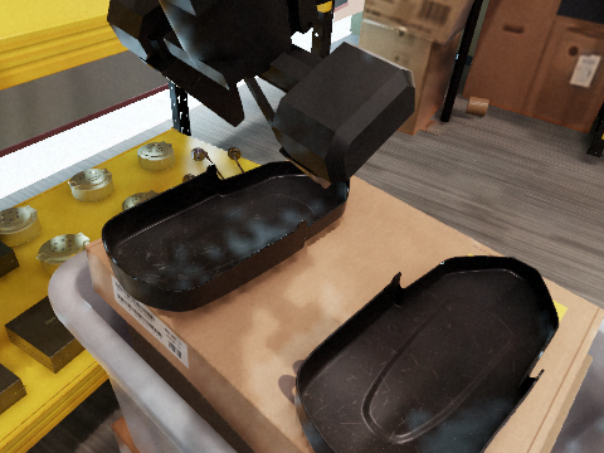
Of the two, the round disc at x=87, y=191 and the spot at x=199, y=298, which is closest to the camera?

spot at x=199, y=298

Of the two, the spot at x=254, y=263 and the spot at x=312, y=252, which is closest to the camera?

spot at x=254, y=263

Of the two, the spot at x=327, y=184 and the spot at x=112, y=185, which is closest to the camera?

spot at x=327, y=184

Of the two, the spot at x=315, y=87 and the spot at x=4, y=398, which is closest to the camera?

spot at x=315, y=87

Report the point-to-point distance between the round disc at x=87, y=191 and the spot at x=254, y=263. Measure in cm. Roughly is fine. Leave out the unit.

84

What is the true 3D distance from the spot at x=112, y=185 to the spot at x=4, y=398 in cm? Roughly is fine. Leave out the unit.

58

